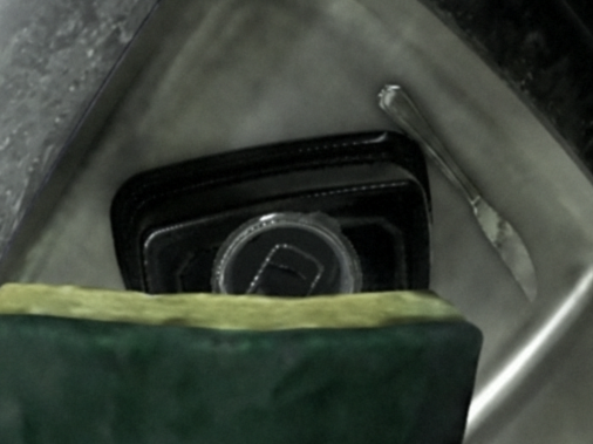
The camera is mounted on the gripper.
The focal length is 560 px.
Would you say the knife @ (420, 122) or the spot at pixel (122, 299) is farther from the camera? knife @ (420, 122)
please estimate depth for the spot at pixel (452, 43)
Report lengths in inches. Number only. 11.1
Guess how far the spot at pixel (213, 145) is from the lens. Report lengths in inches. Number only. 14.3
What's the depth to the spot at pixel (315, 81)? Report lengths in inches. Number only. 14.2
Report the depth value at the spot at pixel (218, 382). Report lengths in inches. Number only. 2.6
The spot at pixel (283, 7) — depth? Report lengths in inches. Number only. 13.5
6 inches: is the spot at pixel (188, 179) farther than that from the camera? Yes
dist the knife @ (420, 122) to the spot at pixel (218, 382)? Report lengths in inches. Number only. 13.3
